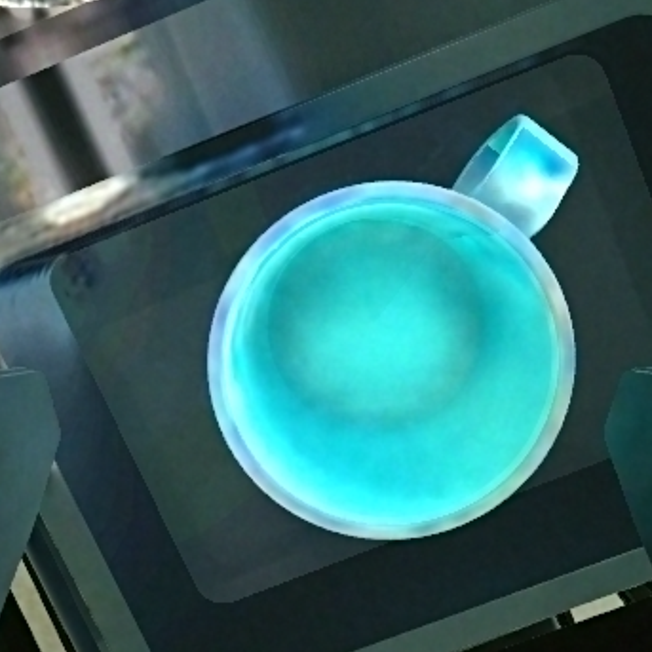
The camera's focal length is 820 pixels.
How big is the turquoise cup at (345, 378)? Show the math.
Actual span ~ 6.1 cm
Edge pixels: (220, 429), (562, 290)
Span in the image = sqrt((562 - 220)**2 + (429 - 290)**2) = 369 px
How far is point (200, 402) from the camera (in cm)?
18.0
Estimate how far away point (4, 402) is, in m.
0.085
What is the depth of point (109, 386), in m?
0.179
